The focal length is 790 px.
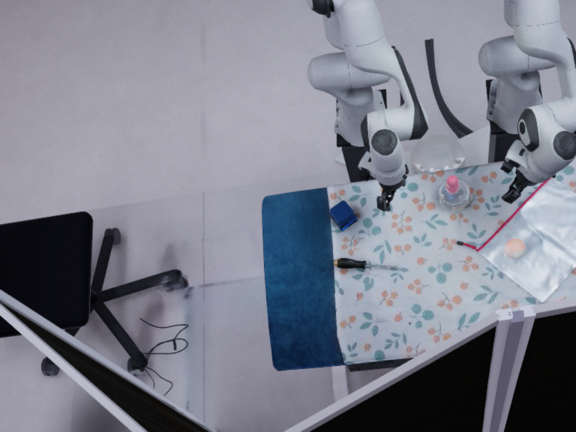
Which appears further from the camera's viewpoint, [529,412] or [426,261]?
[426,261]

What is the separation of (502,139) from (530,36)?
2.229 feet

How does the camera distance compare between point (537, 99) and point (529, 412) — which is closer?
point (529, 412)

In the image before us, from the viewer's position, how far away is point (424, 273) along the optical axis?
238.1cm

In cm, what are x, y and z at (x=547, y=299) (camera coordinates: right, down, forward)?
(75.0, 24.2, 227.6)

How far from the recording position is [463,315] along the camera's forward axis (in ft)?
7.557

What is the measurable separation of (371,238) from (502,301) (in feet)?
1.440

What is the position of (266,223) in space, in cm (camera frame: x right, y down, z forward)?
(-6.9, 2.6, 255.6)

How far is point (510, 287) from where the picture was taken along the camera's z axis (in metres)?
2.311

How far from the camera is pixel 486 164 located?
2.492m

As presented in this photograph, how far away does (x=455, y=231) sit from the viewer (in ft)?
7.933

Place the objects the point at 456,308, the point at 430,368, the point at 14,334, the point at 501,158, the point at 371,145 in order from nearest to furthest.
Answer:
the point at 430,368
the point at 371,145
the point at 456,308
the point at 501,158
the point at 14,334

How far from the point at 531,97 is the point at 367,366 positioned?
0.944m

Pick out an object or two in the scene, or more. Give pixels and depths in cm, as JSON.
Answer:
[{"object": "blue box", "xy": [345, 220], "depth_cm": 244.7}, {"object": "black handled screwdriver", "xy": [348, 265], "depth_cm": 240.9}, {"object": "office chair", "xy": [59, 264], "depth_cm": 293.3}]

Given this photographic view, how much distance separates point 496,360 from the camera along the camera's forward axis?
4.874ft

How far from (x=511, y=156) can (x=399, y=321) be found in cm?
59.8

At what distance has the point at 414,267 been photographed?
7.858 ft

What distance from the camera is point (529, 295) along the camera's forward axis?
2.291 metres
